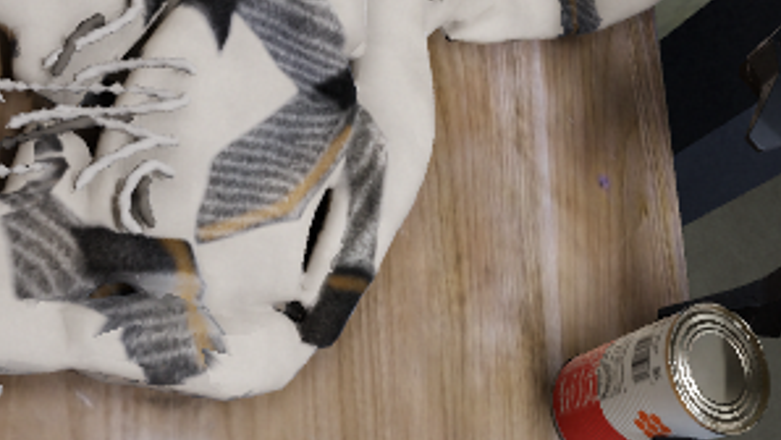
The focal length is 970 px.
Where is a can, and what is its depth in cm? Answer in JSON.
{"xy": [659, 394], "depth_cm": 47.0}
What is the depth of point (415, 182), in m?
0.51
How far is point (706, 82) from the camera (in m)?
0.99
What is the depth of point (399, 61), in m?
0.52
